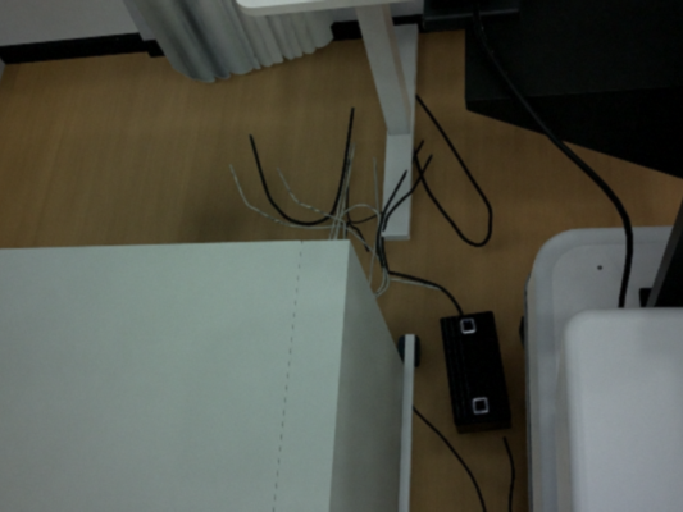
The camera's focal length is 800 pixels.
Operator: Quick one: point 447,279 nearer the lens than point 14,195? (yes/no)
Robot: yes
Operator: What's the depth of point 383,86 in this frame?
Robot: about 1.66m
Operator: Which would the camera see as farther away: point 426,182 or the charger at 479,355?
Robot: point 426,182
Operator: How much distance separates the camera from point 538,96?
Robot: about 0.75m
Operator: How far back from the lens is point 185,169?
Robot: about 1.94m
